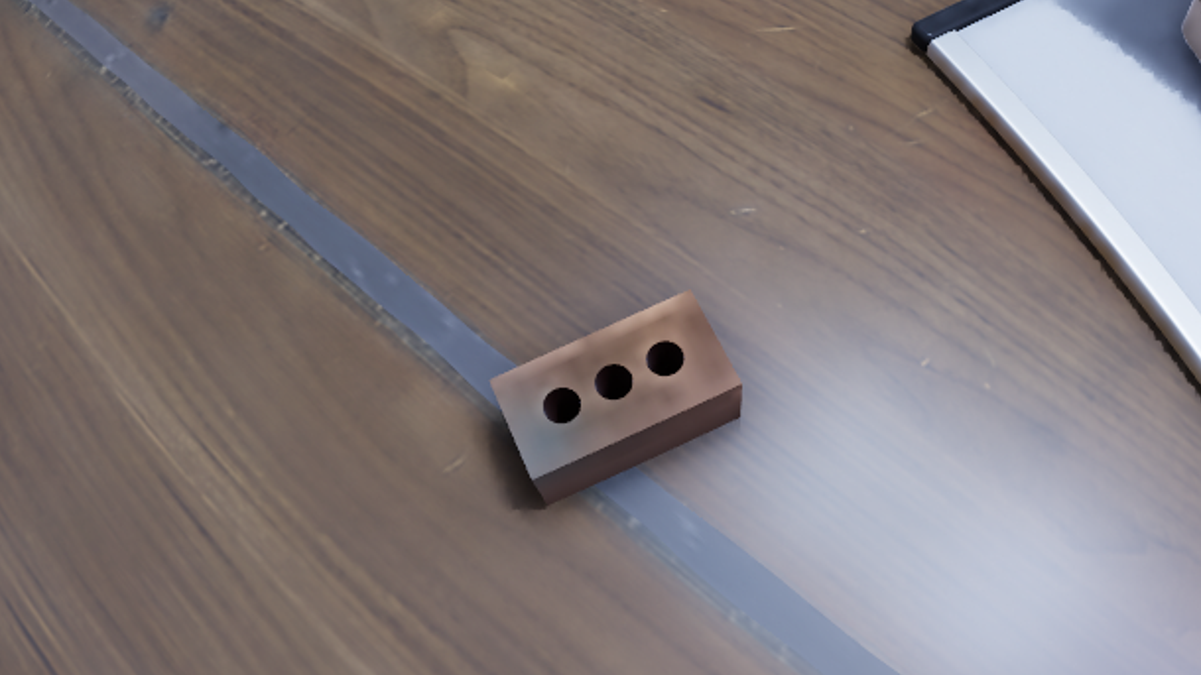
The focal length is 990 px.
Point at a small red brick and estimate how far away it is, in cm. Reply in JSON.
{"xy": [674, 353], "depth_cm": 30.3}
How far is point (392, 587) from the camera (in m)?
0.31
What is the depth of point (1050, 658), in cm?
26.8
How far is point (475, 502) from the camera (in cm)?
31.6
